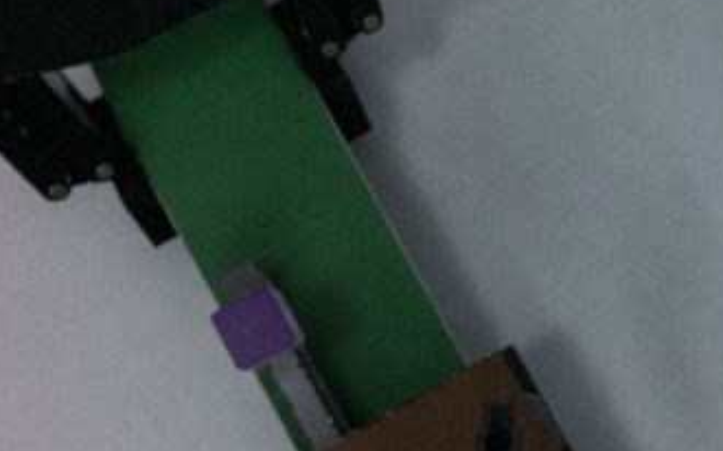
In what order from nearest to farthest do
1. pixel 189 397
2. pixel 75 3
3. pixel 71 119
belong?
1. pixel 75 3
2. pixel 71 119
3. pixel 189 397

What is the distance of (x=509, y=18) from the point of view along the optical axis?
0.993ft

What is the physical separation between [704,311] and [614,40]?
7.1 centimetres

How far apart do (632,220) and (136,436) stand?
0.428ft

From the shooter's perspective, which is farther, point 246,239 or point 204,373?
point 204,373

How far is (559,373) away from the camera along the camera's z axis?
293 millimetres

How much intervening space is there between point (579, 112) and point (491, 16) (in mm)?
33

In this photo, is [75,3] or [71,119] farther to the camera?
[71,119]

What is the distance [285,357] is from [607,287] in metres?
0.095

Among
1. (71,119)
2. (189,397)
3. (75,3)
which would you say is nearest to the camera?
(75,3)

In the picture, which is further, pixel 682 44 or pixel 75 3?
pixel 682 44

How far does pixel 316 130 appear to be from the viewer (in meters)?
0.260

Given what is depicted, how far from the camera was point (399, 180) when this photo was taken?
0.300 metres

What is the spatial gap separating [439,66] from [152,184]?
0.267 feet

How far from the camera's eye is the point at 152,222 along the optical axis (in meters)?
0.272

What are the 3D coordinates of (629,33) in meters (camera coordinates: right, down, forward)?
(0.067, -0.048, 0.301)

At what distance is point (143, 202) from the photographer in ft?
0.878

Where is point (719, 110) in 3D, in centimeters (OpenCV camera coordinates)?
(8.9, -2.9, 29.8)

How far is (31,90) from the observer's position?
0.783 ft

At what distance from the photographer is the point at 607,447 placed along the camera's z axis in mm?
291

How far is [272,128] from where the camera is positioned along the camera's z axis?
10.26 inches

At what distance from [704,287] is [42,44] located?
0.537ft

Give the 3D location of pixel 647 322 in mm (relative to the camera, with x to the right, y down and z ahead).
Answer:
(70, 24, 294)
